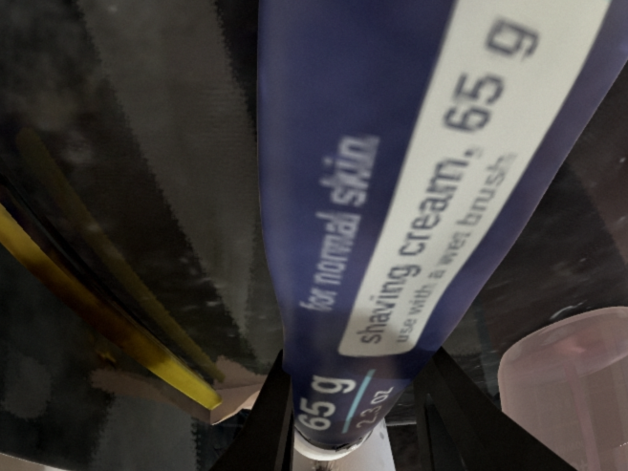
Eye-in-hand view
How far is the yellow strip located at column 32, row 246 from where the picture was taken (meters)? 0.071m
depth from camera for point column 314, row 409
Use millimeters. 92mm
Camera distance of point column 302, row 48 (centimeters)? 3.0cm
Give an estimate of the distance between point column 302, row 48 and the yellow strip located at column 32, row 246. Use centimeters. 7.5cm
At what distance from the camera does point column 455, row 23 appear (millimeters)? 27mm
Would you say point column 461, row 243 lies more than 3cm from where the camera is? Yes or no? yes
